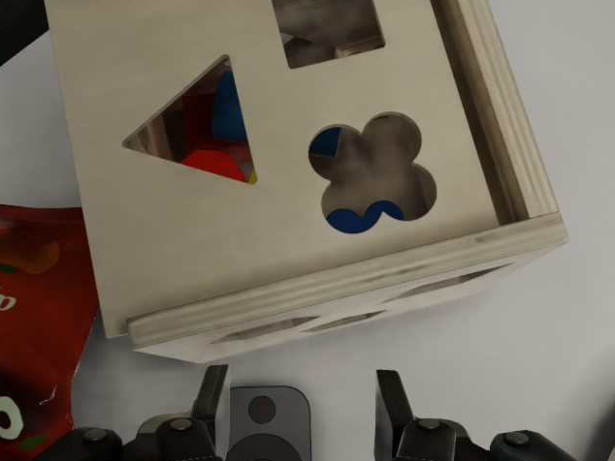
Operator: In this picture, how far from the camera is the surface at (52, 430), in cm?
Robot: It's roughly 28.5 centimeters from the lens.
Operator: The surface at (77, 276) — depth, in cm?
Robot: I'd estimate 31.0 centimeters.
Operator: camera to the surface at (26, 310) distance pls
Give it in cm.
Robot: It's about 29.0 centimeters away.
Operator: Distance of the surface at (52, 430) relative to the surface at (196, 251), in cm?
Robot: 10.6 centimeters
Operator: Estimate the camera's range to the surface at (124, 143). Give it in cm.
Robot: The surface at (124, 143) sits about 25.0 centimeters away.
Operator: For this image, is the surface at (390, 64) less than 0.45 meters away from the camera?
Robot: yes
